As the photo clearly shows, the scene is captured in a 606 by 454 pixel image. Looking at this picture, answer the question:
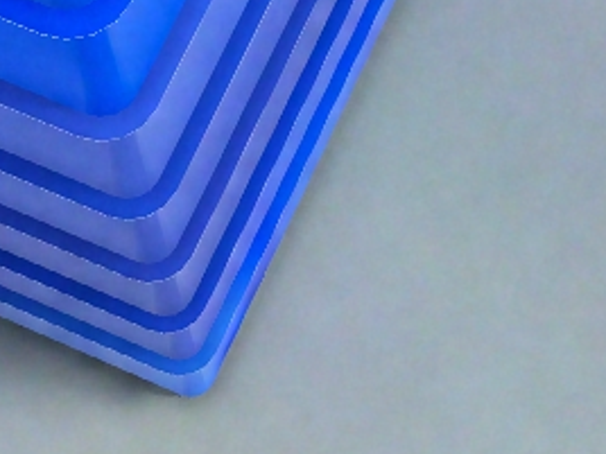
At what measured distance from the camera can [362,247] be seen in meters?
0.781

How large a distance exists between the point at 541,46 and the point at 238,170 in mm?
236

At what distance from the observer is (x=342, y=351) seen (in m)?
0.765

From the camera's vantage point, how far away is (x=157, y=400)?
75.8cm

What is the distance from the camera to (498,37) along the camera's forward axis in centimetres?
81.6

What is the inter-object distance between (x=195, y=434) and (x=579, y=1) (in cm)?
27.9

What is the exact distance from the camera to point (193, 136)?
52.6cm

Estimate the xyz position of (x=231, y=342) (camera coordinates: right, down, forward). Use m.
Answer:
(-0.032, 0.052, 0.761)

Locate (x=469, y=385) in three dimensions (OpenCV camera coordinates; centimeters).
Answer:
(7.4, 7.1, 75.8)

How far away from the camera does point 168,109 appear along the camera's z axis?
1.652 feet

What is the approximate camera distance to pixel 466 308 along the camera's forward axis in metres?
0.771

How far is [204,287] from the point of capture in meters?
0.640

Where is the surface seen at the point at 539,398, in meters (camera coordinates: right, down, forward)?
(0.105, 0.077, 0.756)

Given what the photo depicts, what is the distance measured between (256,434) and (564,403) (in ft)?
0.452

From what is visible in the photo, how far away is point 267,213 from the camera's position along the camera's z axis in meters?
0.716

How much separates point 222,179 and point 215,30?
8.2 centimetres

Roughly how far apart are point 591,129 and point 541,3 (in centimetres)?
6.9
